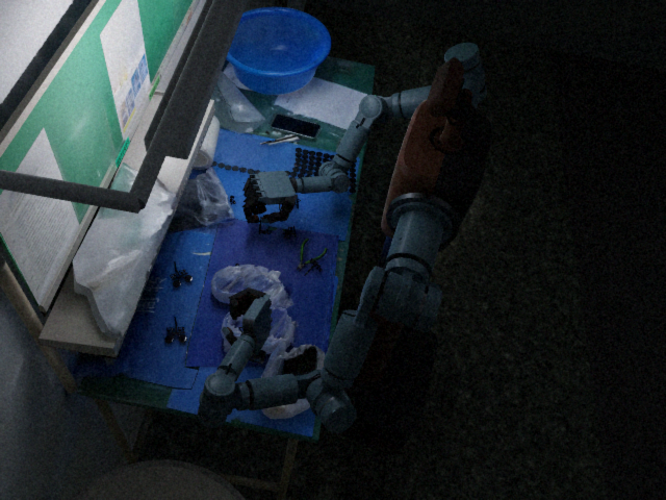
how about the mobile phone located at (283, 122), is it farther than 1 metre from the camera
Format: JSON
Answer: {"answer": true}
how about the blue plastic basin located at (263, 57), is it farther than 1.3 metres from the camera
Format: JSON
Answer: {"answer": true}
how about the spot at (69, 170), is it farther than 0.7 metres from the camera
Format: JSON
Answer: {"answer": true}
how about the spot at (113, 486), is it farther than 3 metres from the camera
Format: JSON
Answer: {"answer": false}
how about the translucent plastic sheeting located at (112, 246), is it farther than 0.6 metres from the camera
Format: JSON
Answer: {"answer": true}
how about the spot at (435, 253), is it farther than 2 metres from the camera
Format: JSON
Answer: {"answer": false}
